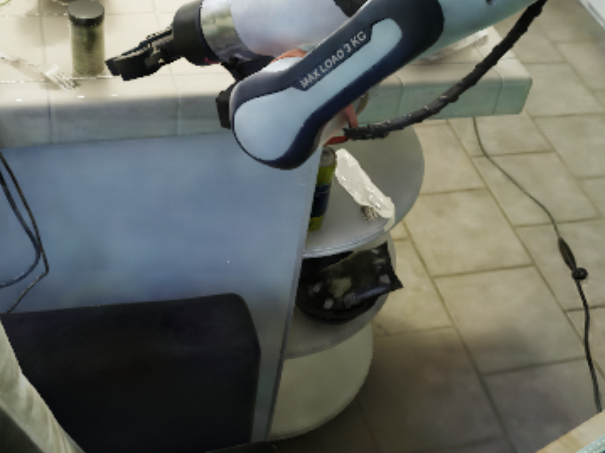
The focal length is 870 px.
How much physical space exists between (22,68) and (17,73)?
0.040 ft

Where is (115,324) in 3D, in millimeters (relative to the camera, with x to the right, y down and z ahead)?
(-254, 132, 1213)

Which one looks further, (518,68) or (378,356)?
(378,356)

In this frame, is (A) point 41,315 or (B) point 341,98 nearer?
(B) point 341,98

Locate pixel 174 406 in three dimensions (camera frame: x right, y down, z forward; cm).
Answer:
(-17.8, 25.1, 124.9)

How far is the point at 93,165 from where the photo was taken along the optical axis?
1.159 meters

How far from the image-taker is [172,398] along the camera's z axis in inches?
48.63

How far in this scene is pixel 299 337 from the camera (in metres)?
1.599

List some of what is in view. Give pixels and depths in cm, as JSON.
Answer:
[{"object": "snack packet", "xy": [326, 287], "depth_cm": 164.1}]

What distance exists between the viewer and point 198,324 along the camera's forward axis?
1.237 metres

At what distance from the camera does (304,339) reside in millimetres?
1598

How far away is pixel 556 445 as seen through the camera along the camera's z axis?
1.057 metres

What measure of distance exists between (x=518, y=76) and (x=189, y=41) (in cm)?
52.5

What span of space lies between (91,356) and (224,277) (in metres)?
0.280

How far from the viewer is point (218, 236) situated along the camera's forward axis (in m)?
1.316

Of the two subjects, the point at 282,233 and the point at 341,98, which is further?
the point at 282,233

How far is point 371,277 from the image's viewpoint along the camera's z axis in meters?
1.602

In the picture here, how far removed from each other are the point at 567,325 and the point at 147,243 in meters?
1.277
